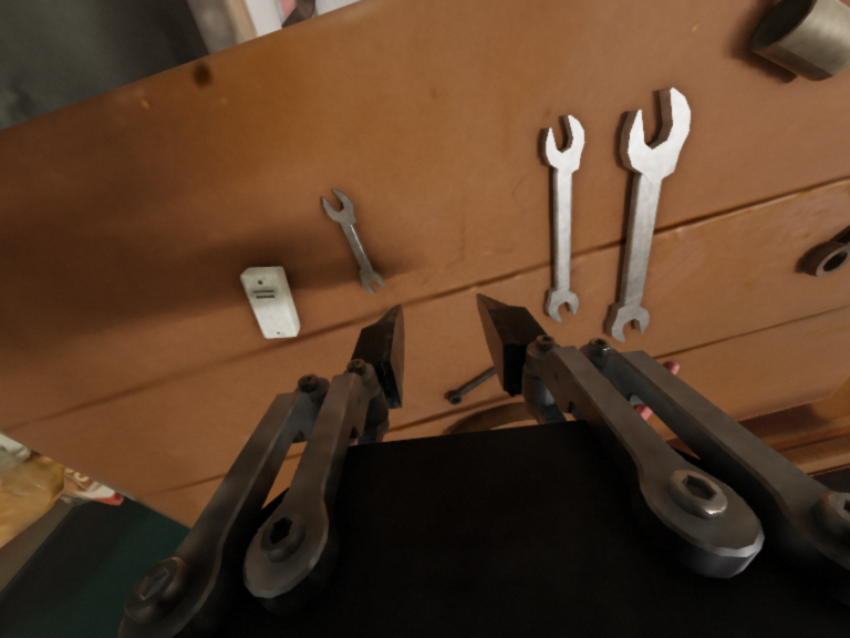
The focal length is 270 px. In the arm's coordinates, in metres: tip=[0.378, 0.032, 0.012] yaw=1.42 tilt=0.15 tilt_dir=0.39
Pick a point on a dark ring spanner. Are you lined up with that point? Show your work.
Dark ring spanner: pixel (835, 251)
Where the gripper would land: (426, 267)
Error right in the image: about 0.312 m
Error up in the image: about -0.041 m (measured in the arm's xy plane; from this camera angle, the point appears above the landing spot)
Image right, in the arm's axes = (cos(yaw), sin(yaw)) = (cos(1.42), sin(1.42)) = (0.150, 0.989)
Image up, in the arm's axes = (-sin(yaw), cos(yaw)) = (-0.989, 0.150)
Move = error right * image right + error up * image up = 0.312 * (0.150, 0.989) + (-0.041) * (-0.989, 0.150) = (0.087, 0.302) m
Target = tip + move = (0.378, 0.032) + (0.087, 0.302) = (0.465, 0.334) m
Distance to move = sqrt(0.087^2 + 0.302^2) = 0.314 m
Lined up (within 0.02 m)? 0.314 >= 0.02, so no
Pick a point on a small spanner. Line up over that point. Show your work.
Small spanner: pixel (342, 216)
Where the gripper would land: (426, 267)
Error right in the image: about -0.044 m
Error up in the image: about 0.042 m
Image right, in the arm's axes = (cos(yaw), sin(yaw)) = (cos(1.42), sin(1.42)) = (0.150, 0.989)
Image up, in the arm's axes = (-sin(yaw), cos(yaw)) = (-0.989, 0.150)
Move = error right * image right + error up * image up = -0.044 * (0.150, 0.989) + 0.042 * (-0.989, 0.150) = (-0.048, -0.037) m
Target = tip + move = (0.378, 0.032) + (-0.048, -0.037) = (0.330, -0.005) m
Distance to move = sqrt((-0.048)^2 + (-0.037)^2) = 0.061 m
Already lined up (within 0.02 m)? 0.061 >= 0.02, so no
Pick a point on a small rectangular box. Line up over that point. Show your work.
Small rectangular box: pixel (282, 321)
Where the gripper would land: (426, 267)
Error right in the image: about -0.100 m
Error up in the image: about -0.014 m
Image right, in the arm's axes = (cos(yaw), sin(yaw)) = (cos(1.42), sin(1.42)) = (0.150, 0.989)
Image up, in the arm's axes = (-sin(yaw), cos(yaw)) = (-0.989, 0.150)
Move = error right * image right + error up * image up = -0.100 * (0.150, 0.989) + (-0.014) * (-0.989, 0.150) = (-0.001, -0.101) m
Target = tip + move = (0.378, 0.032) + (-0.001, -0.101) = (0.377, -0.069) m
Distance to move = sqrt((-0.001)^2 + (-0.101)^2) = 0.101 m
Already lined up (within 0.02 m)? 0.101 >= 0.02, so no
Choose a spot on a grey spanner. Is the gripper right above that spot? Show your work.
Grey spanner: pixel (634, 269)
Where the gripper would land: (426, 267)
Error right in the image: about 0.151 m
Error up in the image: about -0.027 m
Image right, in the arm's axes = (cos(yaw), sin(yaw)) = (cos(1.42), sin(1.42)) = (0.150, 0.989)
Image up, in the arm's axes = (-sin(yaw), cos(yaw)) = (-0.989, 0.150)
Move = error right * image right + error up * image up = 0.151 * (0.150, 0.989) + (-0.027) * (-0.989, 0.150) = (0.049, 0.145) m
Target = tip + move = (0.378, 0.032) + (0.049, 0.145) = (0.427, 0.177) m
Distance to move = sqrt(0.049^2 + 0.145^2) = 0.153 m
Lined up (within 0.02 m)? 0.153 >= 0.02, so no
